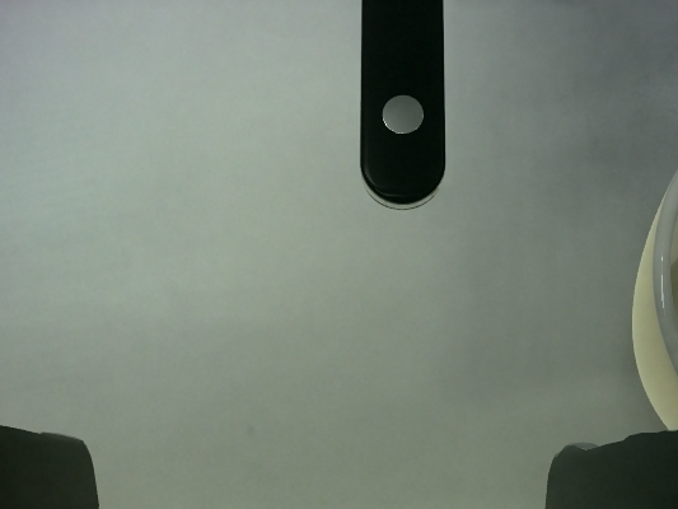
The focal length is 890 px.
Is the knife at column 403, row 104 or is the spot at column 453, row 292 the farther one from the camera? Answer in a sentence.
Checking the knife at column 403, row 104 against the spot at column 453, row 292, the farther from the camera turns out to be the spot at column 453, row 292.
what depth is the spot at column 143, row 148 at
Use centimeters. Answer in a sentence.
The spot at column 143, row 148 appears at a camera distance of 29 cm.
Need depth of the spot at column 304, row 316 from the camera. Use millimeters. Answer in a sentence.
The depth of the spot at column 304, row 316 is 263 mm.
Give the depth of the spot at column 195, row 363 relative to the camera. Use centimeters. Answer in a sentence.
The distance between the lens and the spot at column 195, row 363 is 27 cm.
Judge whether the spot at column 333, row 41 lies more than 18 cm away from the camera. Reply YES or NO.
YES.
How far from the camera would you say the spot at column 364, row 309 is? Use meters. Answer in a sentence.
Looking through the camera, the spot at column 364, row 309 is about 0.26 m away.
